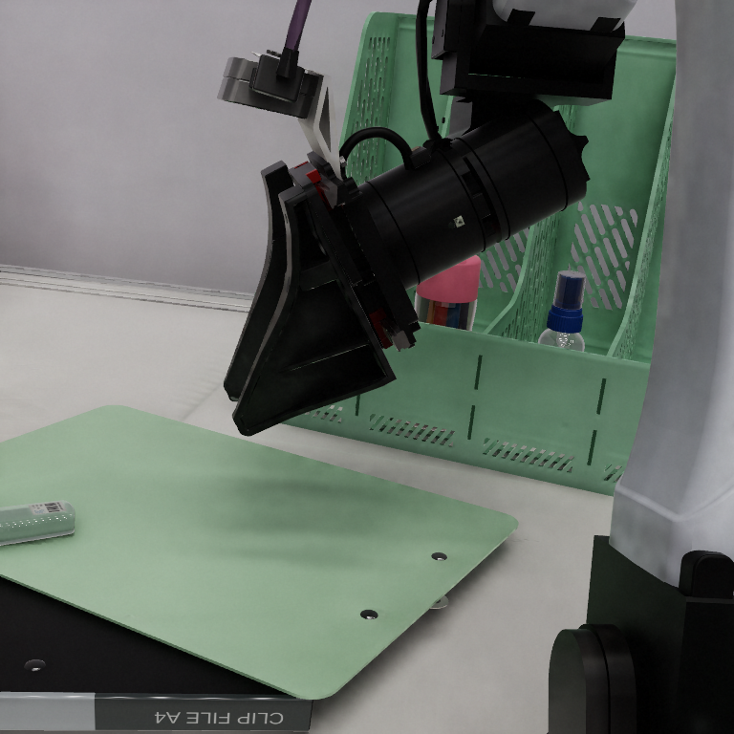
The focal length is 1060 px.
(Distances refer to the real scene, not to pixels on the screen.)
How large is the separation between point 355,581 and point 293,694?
100mm

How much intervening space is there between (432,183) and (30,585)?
0.268m

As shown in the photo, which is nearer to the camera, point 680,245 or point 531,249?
point 680,245

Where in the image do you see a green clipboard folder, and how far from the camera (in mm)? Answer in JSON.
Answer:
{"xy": [249, 551], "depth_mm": 544}

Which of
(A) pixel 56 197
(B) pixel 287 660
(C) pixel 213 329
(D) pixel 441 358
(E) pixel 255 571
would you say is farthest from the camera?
(A) pixel 56 197

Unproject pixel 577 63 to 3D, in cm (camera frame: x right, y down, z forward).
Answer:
(10.1, -14.6, 50.9)

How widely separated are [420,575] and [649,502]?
26.3cm

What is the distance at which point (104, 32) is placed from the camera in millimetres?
1017

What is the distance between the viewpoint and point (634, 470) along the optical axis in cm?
29.8

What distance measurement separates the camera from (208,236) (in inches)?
42.21

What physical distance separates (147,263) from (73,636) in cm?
67.2

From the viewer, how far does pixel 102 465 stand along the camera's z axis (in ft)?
2.099

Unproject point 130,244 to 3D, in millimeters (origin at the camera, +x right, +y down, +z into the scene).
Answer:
(-242, -126, 1084)

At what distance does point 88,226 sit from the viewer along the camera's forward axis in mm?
1082

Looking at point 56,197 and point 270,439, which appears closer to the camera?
point 270,439

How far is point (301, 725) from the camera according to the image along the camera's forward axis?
0.436 meters

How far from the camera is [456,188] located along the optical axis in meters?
0.503

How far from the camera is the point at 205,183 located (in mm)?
1055
